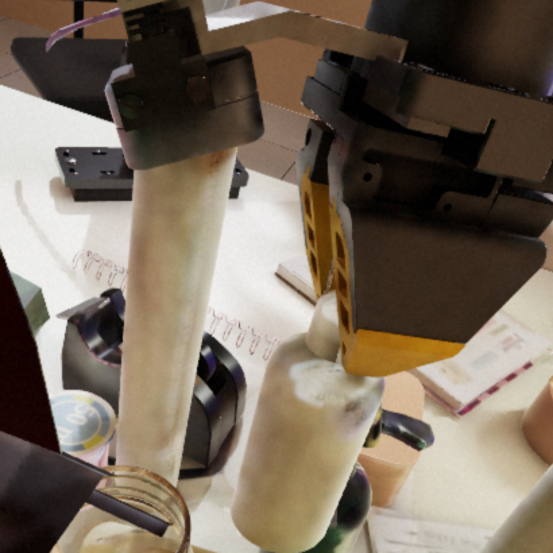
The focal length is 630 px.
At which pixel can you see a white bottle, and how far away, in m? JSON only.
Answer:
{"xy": [306, 478], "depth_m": 0.232}

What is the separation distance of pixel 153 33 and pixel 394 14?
0.065 m

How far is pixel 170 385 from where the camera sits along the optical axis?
0.303 metres

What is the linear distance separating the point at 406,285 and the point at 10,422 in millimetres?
114

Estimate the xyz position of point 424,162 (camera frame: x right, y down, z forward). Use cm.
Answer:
(4.0, -2.9, 18.5)

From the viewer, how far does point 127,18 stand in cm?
16.2

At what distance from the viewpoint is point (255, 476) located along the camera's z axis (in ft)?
0.795

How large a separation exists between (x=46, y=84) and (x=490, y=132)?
1569 millimetres

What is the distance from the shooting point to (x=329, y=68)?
0.211 metres

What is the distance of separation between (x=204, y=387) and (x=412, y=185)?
0.805 feet

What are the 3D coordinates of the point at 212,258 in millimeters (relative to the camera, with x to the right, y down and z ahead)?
(-28, -6, 272)

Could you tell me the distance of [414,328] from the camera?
0.192 m

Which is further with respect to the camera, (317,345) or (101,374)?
(101,374)

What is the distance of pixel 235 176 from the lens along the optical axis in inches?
27.86

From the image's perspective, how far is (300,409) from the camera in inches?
8.73

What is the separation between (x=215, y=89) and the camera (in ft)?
0.595
